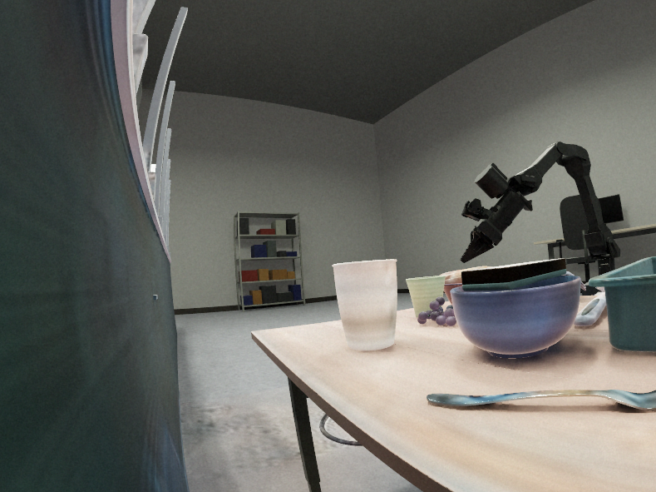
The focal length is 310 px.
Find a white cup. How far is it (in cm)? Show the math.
Position in the image: (367, 294)
Edge pixels: (364, 261), (370, 350)
Size in the image = √((370 − 364)² + (350 − 261)²) = 89 px
Actual size ≈ 11.0 cm
Distance = focal length × actual size ÷ size in the image = 310 × 11.0 ÷ 89 = 38.3 cm
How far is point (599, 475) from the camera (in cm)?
7.8
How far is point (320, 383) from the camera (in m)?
0.257
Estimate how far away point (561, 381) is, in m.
0.186
